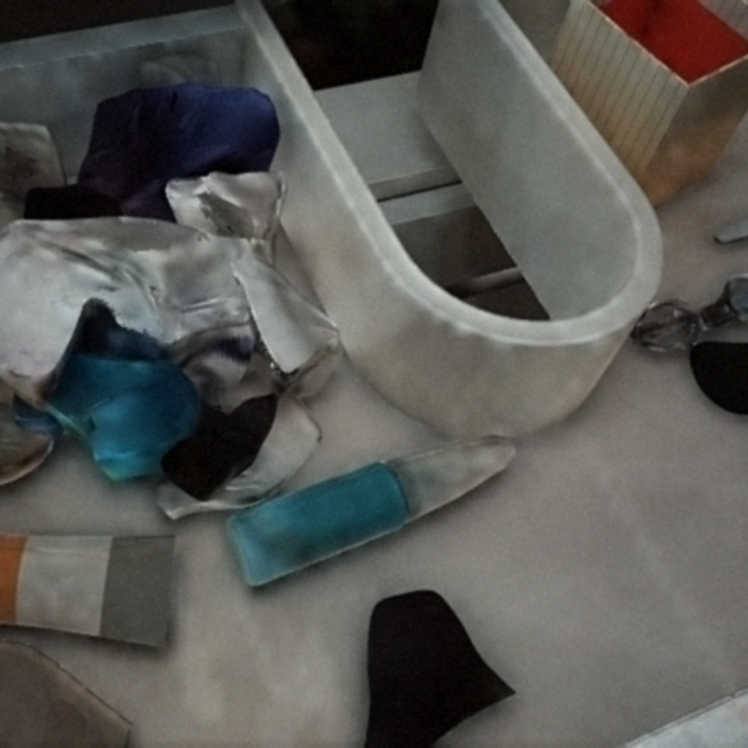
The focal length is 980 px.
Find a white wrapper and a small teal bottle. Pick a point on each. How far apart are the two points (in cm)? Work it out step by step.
White wrapper: at (282, 323), depth ≈ 36.0 cm
Small teal bottle: at (276, 530), depth ≈ 34.2 cm
Offset in the image plane ≈ 7.4 cm
Depth offset = 36.0 - 34.2 = 1.8 cm
Total distance = √(offset in the image plane² + depth offset²) = √(7.4² + 1.8²) = 7.6 cm
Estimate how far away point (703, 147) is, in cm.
46.7
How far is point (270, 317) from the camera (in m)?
0.359
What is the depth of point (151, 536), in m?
0.348
